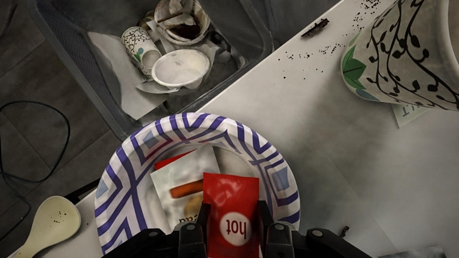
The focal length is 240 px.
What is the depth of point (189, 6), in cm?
72.0
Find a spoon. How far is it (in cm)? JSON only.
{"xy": [44, 234], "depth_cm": 20.9}
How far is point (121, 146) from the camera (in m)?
0.17
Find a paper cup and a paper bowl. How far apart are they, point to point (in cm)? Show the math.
Paper cup: at (139, 46), depth ≈ 66.2 cm
Paper bowl: at (169, 68), depth ≈ 70.1 cm
Difference across the image ≈ 8.7 cm
Depth difference = 70.1 − 66.2 = 3.9 cm
Straight-line distance = √(difference across the image² + depth difference²) = √(8.7² + 3.9²) = 9.5 cm
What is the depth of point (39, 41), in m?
1.05
